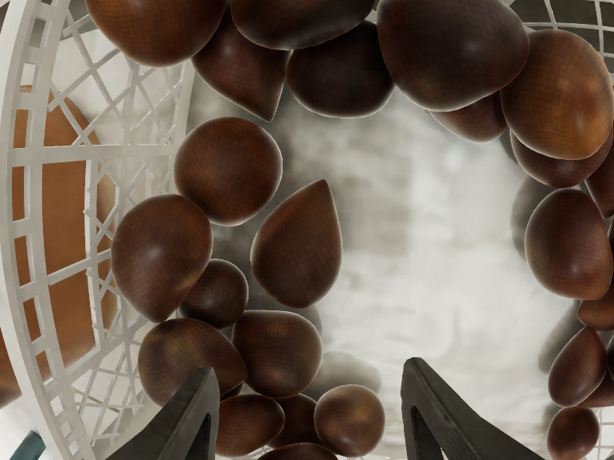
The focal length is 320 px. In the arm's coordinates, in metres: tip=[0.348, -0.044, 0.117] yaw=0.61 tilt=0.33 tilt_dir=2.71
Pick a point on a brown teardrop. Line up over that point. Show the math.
Brown teardrop: at (305, 271)
Going straight down, the gripper lands at: (331, 274)
Gap right in the picture ≈ -0.008 m
Gap up in the picture ≈ 0.019 m
Picture right, in the arm's axes = (cos(yaw), sin(yaw)) = (cos(0.61), sin(0.61)) = (0.820, 0.573)
Picture up, in the arm's axes = (-sin(yaw), cos(yaw)) = (-0.573, 0.820)
Move = gap right · picture right + gap up · picture up = -0.008 · (0.820, 0.573) + 0.019 · (-0.573, 0.820) = (-0.017, 0.011) m
New position = tip + move = (0.348, -0.044) + (-0.017, 0.011) = (0.331, -0.033) m
Distance to move = √((-0.017)² + 0.011²) = 0.02025 m
Already lined up (within 0.02 m)? 0.02025 ≥ 0.02, so no
